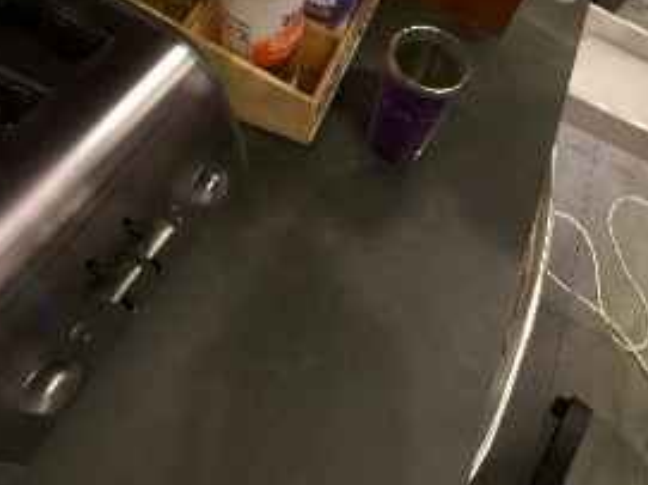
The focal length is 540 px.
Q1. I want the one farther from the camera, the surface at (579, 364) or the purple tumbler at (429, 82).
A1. surface at (579, 364)

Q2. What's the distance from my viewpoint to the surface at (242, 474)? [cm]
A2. 51

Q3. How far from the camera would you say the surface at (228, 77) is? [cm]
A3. 55

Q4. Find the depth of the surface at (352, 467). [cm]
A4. 51

